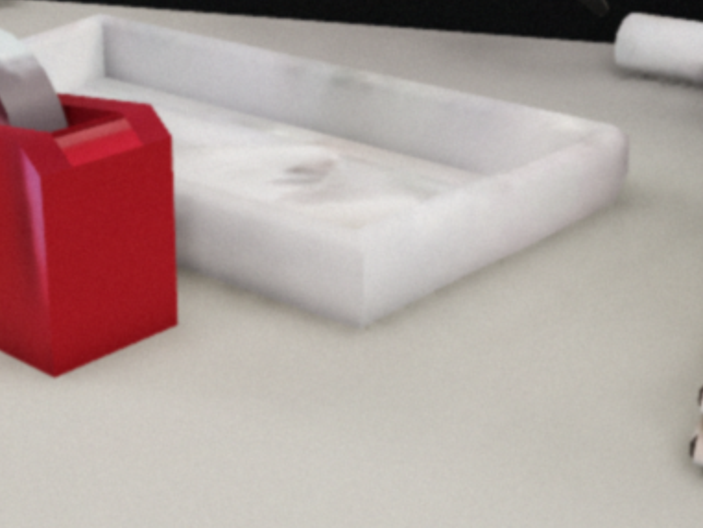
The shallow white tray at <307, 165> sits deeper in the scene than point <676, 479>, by 26.1 cm.
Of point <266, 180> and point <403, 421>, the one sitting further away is point <266, 180>.
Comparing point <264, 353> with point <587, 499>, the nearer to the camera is point <587, 499>.
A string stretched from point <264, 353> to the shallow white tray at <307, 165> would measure 20.6 cm.
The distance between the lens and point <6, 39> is 51.3 cm.
